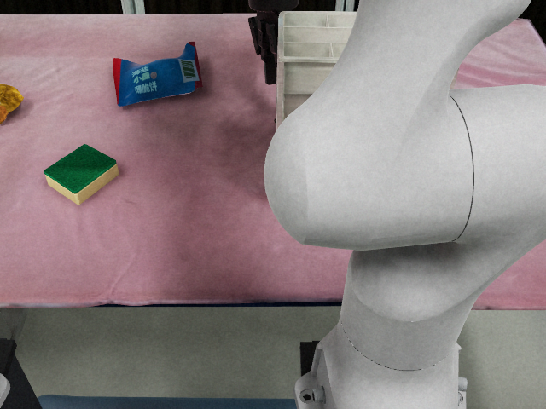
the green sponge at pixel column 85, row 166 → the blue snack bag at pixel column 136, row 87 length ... 20cm
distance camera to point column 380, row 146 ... 40cm
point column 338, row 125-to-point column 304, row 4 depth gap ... 125cm
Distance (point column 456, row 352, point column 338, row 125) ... 34cm
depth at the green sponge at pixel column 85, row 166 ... 92cm
